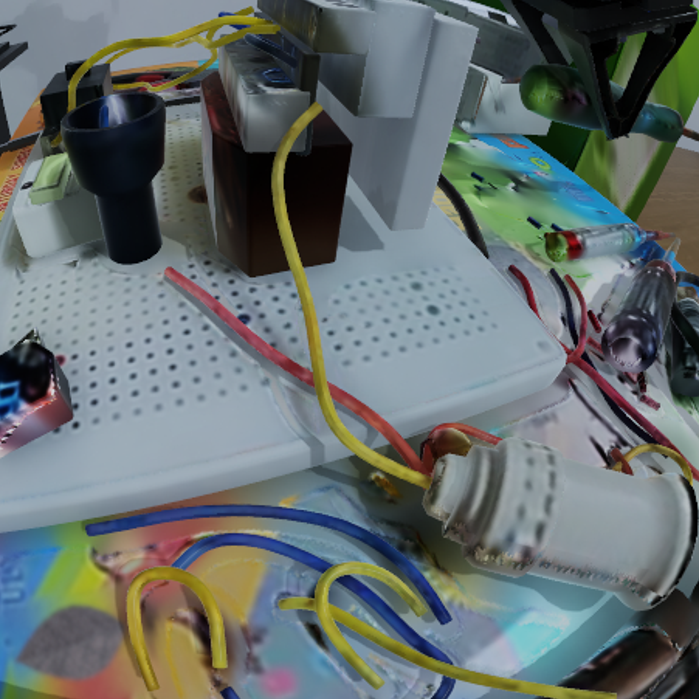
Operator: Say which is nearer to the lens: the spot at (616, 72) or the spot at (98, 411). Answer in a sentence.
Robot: The spot at (616, 72) and the spot at (98, 411) differ in depth, and the closer of them is the spot at (98, 411).
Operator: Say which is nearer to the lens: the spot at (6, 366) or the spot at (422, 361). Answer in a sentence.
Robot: The spot at (6, 366) and the spot at (422, 361) differ in depth, and the closer of them is the spot at (6, 366).
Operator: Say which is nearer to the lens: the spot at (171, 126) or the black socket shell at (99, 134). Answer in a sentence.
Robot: The spot at (171, 126) and the black socket shell at (99, 134) differ in depth, and the closer of them is the black socket shell at (99, 134).
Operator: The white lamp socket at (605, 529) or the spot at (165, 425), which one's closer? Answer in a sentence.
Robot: Looking at the spot at (165, 425) and the white lamp socket at (605, 529), the camera sits closer to the white lamp socket at (605, 529).
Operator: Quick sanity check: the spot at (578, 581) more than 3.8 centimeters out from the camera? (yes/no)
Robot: yes
